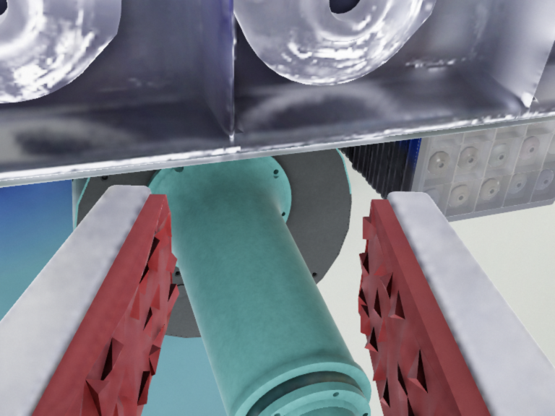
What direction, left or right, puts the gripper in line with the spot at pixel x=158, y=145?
left
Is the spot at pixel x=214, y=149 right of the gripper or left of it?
left
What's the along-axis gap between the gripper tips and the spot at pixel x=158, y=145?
0.035 metres
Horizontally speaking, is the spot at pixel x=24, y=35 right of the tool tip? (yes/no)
no
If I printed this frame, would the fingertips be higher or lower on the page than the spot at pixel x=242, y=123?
lower
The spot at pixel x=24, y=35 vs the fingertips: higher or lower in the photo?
higher
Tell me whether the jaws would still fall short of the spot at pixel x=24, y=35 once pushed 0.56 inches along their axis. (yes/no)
yes
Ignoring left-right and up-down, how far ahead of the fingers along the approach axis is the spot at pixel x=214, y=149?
0.037 metres
